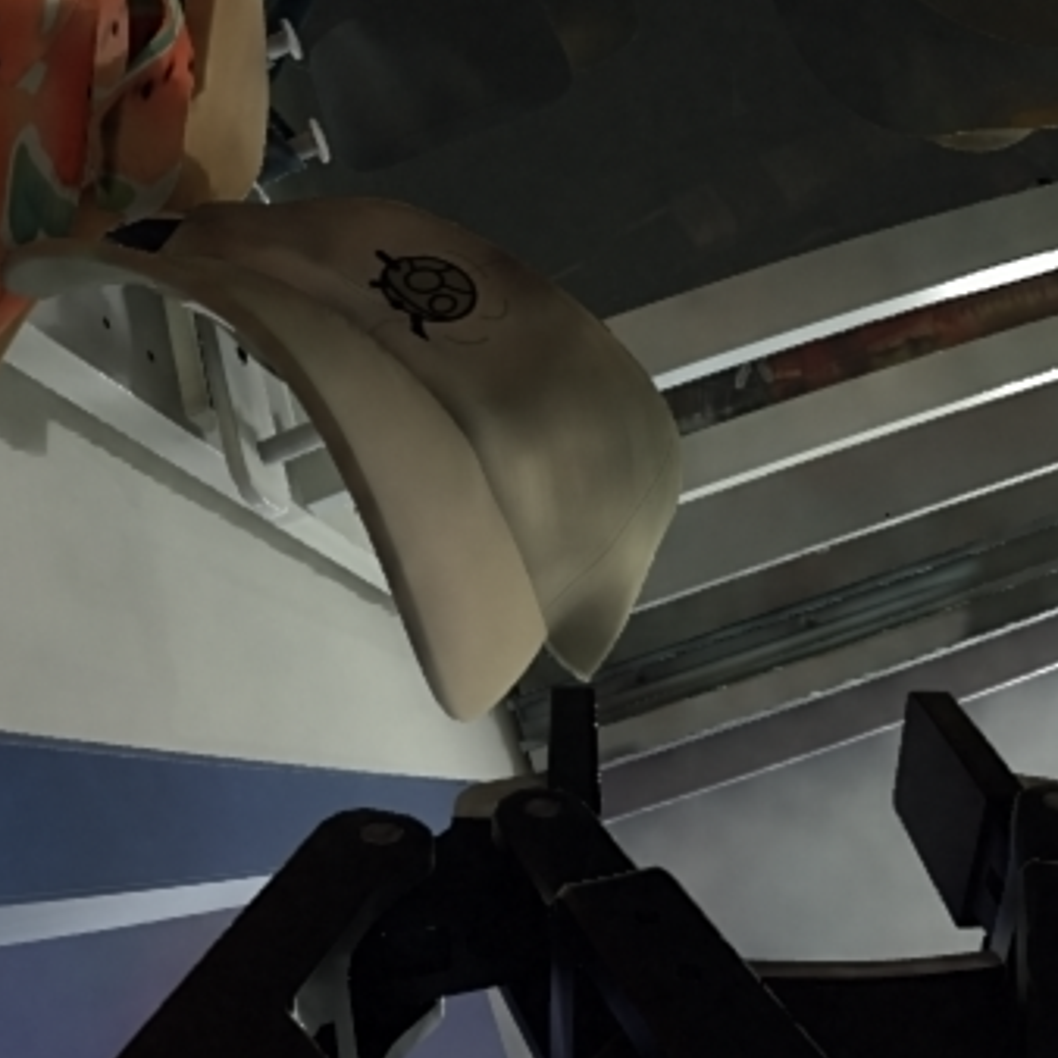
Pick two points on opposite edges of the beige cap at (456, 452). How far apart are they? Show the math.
True size ~ 16.6 cm
Opposite edges: (198, 203), (628, 618)
Size in the image = sqrt((628 - 198)**2 + (618 - 203)**2) = 598 px
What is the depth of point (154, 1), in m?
0.239
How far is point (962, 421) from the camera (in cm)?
90.9
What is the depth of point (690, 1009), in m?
0.084
